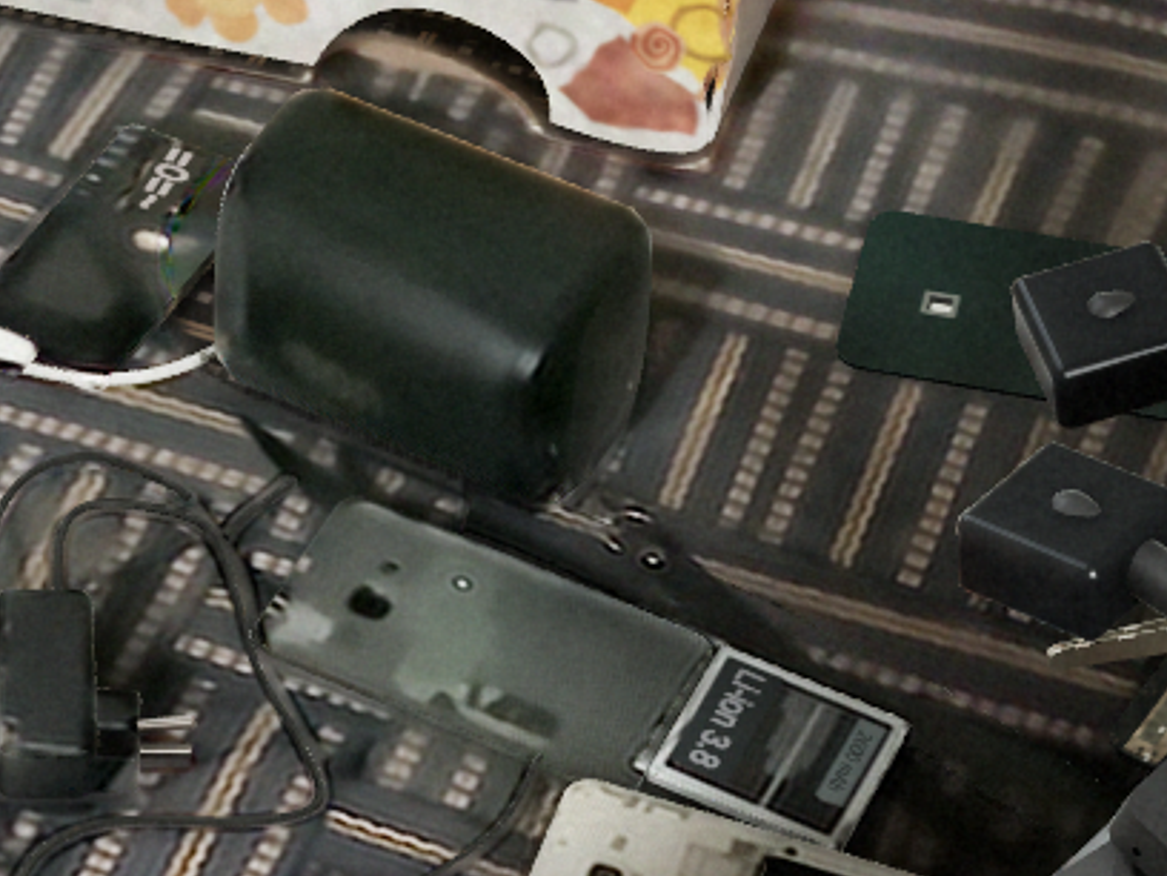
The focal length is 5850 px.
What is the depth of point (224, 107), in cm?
188.0
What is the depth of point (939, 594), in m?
1.74
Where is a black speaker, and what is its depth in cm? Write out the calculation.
Location: (364, 250)
Edges: (220, 211), (640, 379)
Size in pixels = sqrt((640 - 220)^2 + (379 - 211)^2) = 452 px
Real size: about 13.6 cm
Distance = focal length * real size / size in pixels = 5850 * 13.6 / 452 = 176.0 cm
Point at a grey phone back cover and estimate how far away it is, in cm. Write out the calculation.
Location: (470, 619)
Edges: (294, 566), (674, 724)
Size in pixels = sqrt((674 - 294)^2 + (724 - 566)^2) = 412 px
Real size: about 12.2 cm
Distance = focal length * real size / size in pixels = 5850 * 12.2 / 412 = 173.2 cm
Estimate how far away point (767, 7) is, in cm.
190.6
